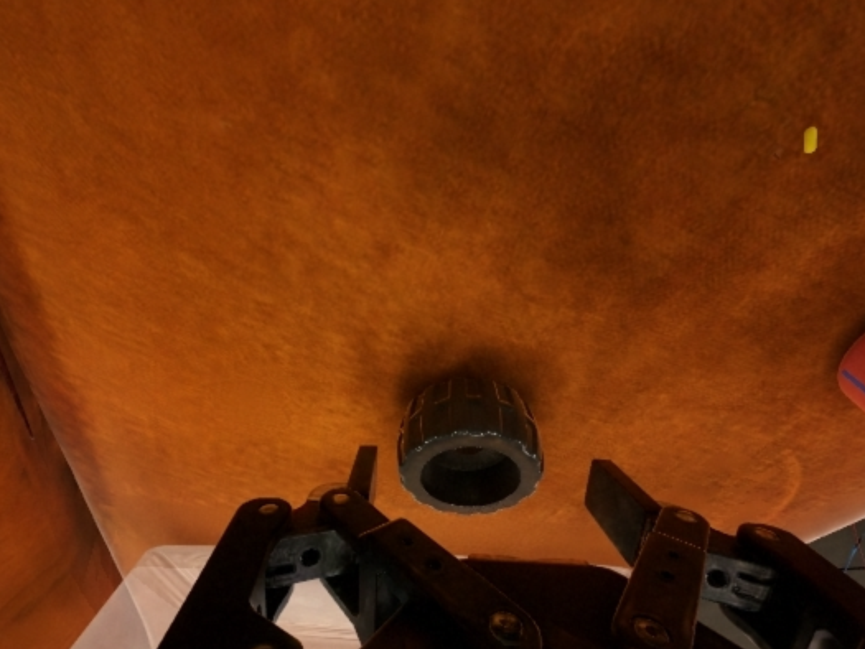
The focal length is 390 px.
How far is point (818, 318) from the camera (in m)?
0.14
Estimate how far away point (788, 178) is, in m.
0.11
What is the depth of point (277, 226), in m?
0.13
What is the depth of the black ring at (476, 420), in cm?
15.1
